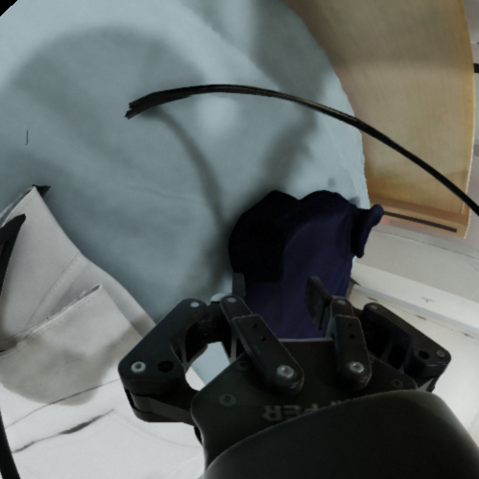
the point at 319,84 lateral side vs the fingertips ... right
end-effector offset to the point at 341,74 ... right: 90 millimetres, then up: 206 millimetres, then forward: 99 millimetres
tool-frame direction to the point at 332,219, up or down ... up
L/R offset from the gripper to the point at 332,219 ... right: 63 millimetres
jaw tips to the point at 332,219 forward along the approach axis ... 57 millimetres
